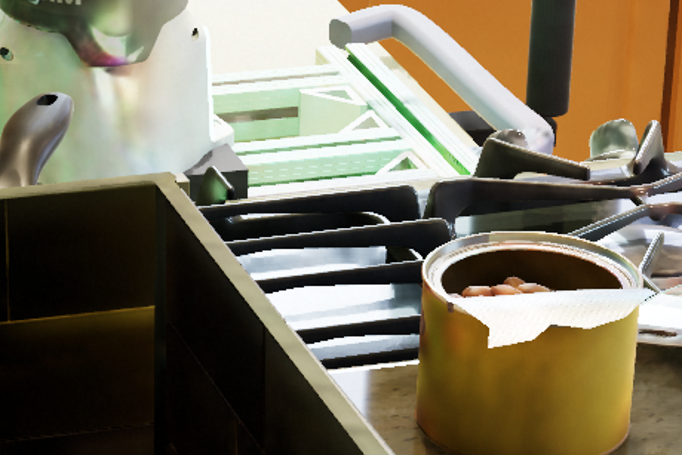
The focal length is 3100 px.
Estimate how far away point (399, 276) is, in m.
1.621
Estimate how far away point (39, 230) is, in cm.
110.3
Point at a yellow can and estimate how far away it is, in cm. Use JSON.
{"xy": [577, 354], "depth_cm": 115.5}
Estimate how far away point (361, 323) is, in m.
1.552
